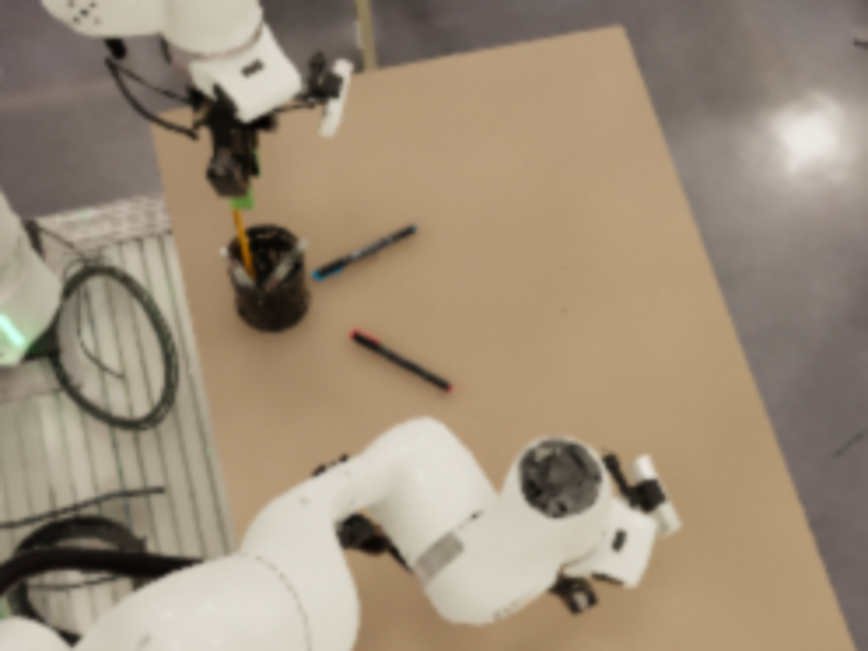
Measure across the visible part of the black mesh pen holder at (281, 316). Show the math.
Actual span ≈ 12.1 cm
Opposite edges: (259, 224), (277, 332)
Span in the image = sqrt((277 - 259)^2 + (332 - 224)^2) = 109 px
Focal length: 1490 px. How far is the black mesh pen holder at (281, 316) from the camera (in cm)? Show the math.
Distance = focal length * actual span / span in the image = 1490 * 12.1 / 109 = 165.4 cm
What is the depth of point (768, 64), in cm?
298.5
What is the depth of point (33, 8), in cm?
291.4
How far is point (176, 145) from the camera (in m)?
1.758
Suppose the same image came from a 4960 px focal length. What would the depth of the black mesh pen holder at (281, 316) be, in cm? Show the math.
Distance = focal length * actual span / span in the image = 4960 * 12.1 / 109 = 550.6 cm
